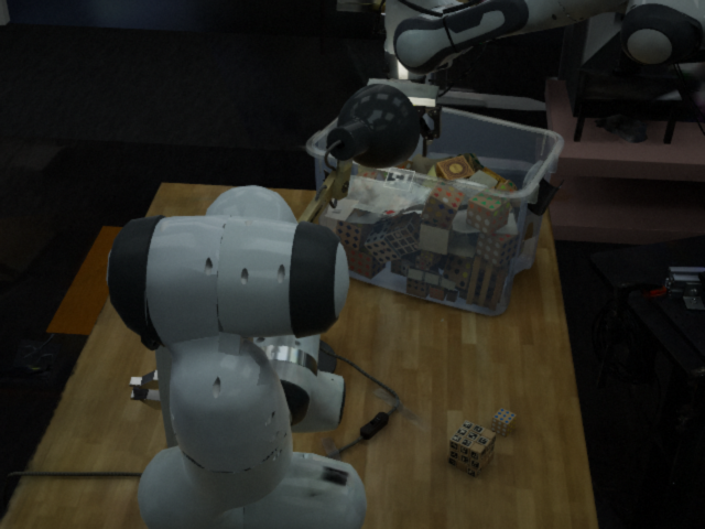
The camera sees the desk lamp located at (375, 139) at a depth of 1.70 meters.
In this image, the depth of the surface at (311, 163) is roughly 3.93 meters.
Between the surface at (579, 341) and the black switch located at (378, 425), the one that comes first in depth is the black switch located at (378, 425).
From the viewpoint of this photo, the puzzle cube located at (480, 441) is 1.57 meters away.
